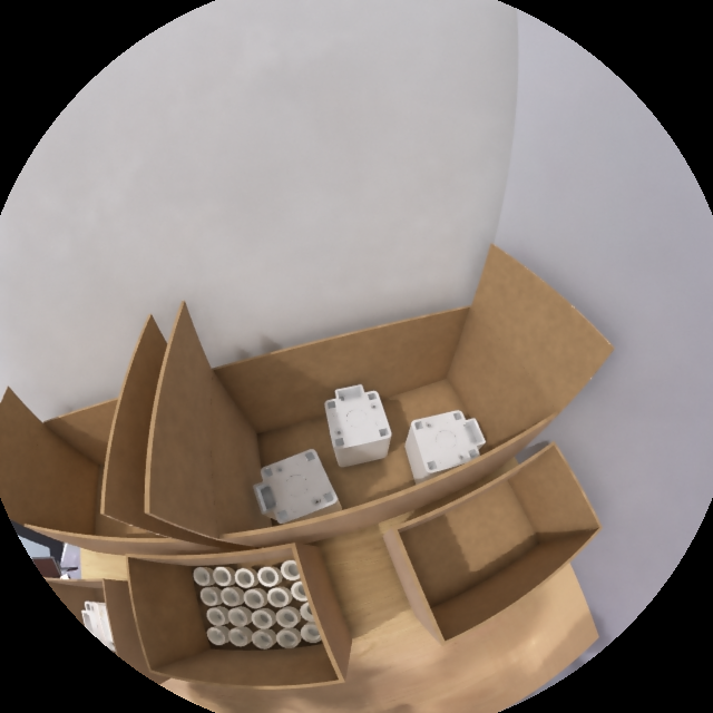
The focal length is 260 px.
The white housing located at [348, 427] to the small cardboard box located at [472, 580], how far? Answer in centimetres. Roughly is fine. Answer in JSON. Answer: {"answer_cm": 21}
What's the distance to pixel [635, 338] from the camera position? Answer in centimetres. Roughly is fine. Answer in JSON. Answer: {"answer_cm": 11}
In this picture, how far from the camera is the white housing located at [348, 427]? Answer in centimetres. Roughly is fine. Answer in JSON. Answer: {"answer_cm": 25}
